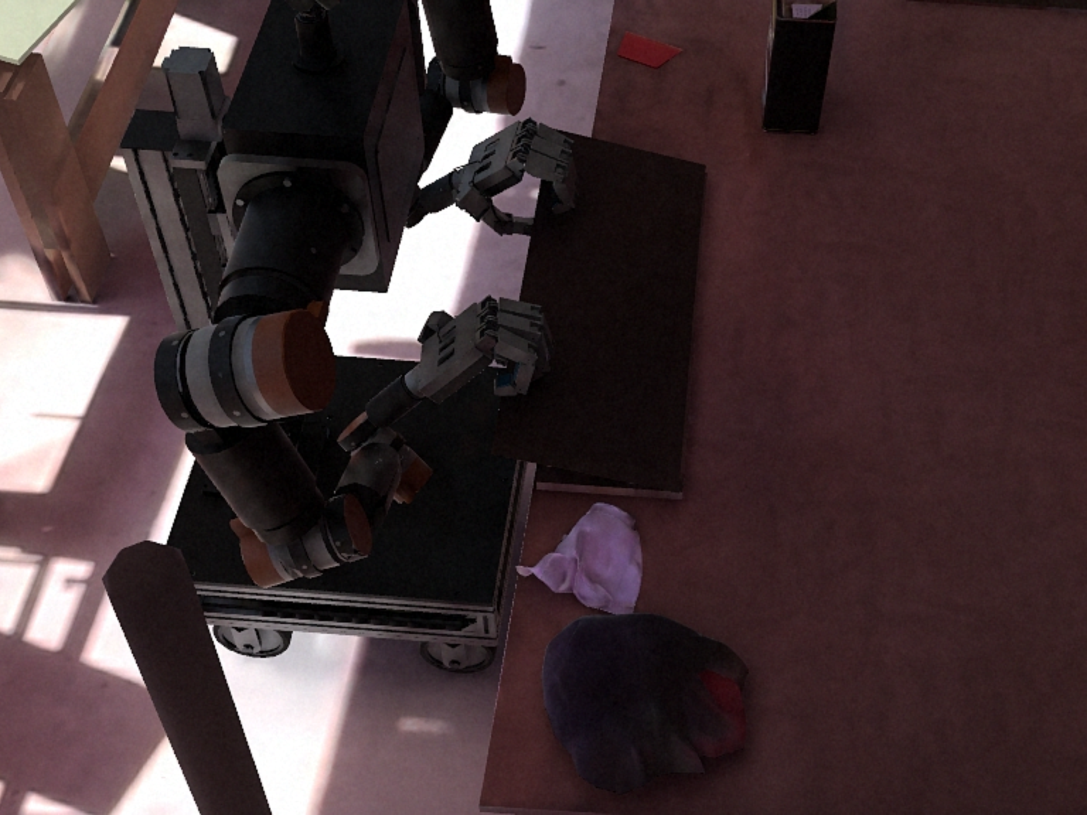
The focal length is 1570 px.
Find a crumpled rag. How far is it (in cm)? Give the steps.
Position in the image: (610, 563)
Edge pixels: (572, 592), (610, 505)
Span in pixels = √((610 − 572)² + (592 − 505)²) = 95 px
Actual span ≈ 13.2 cm
Distance from the camera = focal length × actual span / span in pixels = 1570 × 13.2 / 95 = 218.1 cm
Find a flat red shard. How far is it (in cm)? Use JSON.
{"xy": [643, 51], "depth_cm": 282.9}
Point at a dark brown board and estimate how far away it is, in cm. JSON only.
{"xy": [552, 478], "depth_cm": 218.6}
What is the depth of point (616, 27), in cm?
287.8
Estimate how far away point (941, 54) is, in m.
2.86
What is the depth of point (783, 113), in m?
2.67
